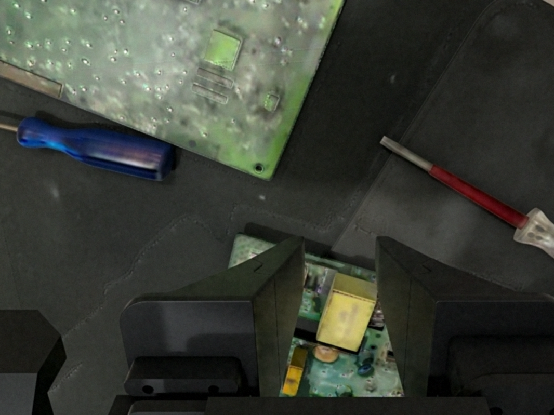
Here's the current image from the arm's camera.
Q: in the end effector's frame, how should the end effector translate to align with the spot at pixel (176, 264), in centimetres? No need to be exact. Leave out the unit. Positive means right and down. (-7, +5)
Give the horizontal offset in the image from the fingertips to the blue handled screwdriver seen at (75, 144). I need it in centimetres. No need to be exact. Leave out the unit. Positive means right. -11
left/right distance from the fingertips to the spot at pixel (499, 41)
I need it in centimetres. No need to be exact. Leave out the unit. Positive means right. +6
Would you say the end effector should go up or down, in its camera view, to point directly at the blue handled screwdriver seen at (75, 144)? up
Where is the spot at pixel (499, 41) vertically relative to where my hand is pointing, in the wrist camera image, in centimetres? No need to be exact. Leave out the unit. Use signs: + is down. -6
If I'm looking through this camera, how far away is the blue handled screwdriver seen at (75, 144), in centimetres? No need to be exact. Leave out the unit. 24
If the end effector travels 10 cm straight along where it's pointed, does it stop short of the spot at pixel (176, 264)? No
